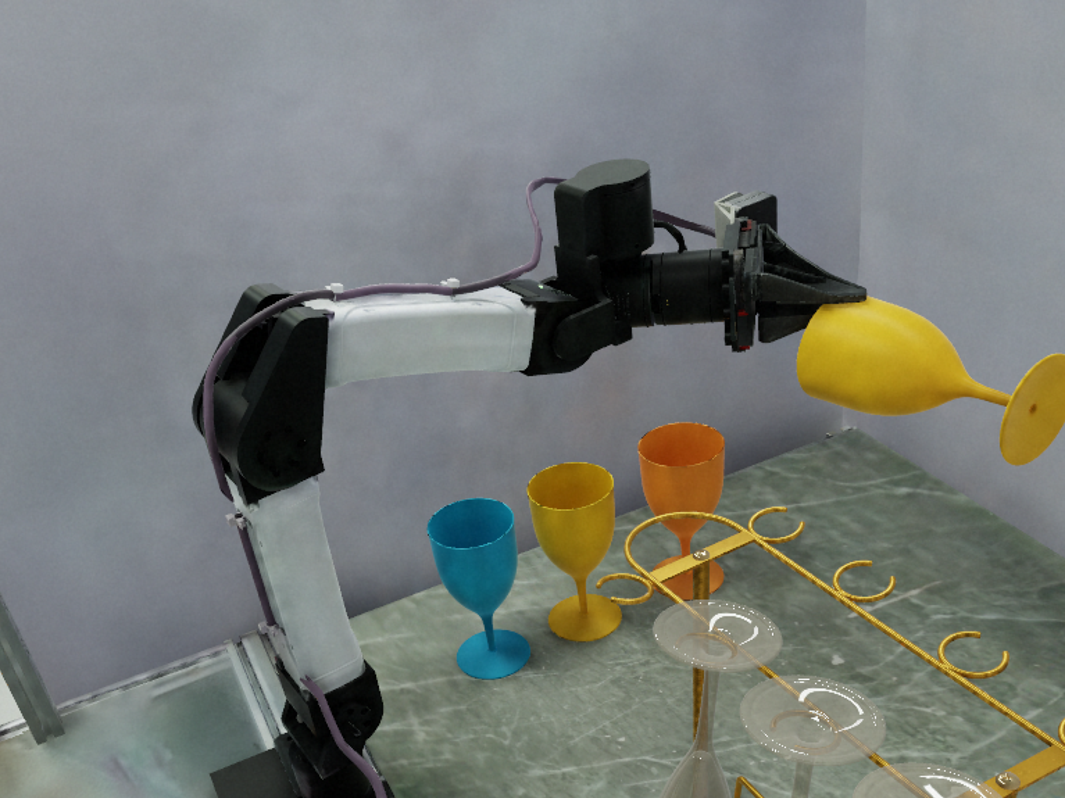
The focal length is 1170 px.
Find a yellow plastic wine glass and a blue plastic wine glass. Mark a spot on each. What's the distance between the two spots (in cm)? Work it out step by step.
Yellow plastic wine glass: pixel (837, 367), depth ≈ 84.3 cm
Blue plastic wine glass: pixel (461, 550), depth ≈ 107.1 cm
Difference in the image plane ≈ 29.0 cm
Depth difference = 107.1 - 84.3 = 22.8 cm
Distance = √(difference in the image plane² + depth difference²) = √(29.0² + 22.8²) = 36.9 cm
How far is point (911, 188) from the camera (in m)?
1.23
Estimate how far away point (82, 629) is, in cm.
123.4
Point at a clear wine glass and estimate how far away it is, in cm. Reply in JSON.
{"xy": [896, 797], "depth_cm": 54.7}
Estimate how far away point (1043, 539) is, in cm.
120.0
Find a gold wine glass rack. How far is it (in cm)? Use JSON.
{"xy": [1035, 770], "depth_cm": 55.9}
